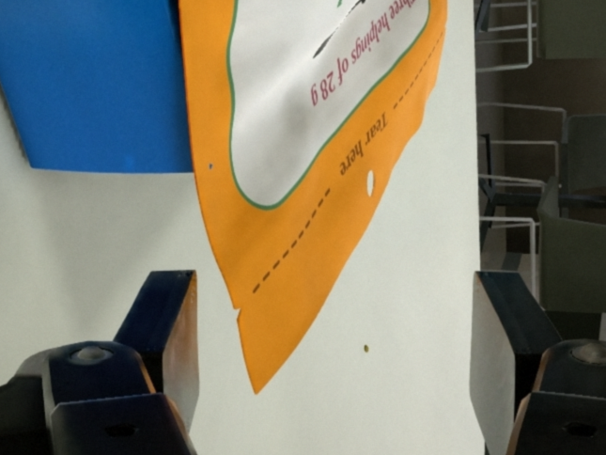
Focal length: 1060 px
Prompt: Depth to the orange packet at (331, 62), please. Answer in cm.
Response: Around 24.6 centimetres.

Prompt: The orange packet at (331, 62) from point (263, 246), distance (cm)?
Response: Roughly 5.3 centimetres in a straight line.

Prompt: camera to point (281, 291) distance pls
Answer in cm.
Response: Close to 22.4 centimetres.

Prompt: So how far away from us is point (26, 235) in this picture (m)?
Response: 0.211 metres from the camera.

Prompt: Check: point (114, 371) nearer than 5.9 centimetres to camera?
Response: No.

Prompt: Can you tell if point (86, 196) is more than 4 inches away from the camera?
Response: Yes.

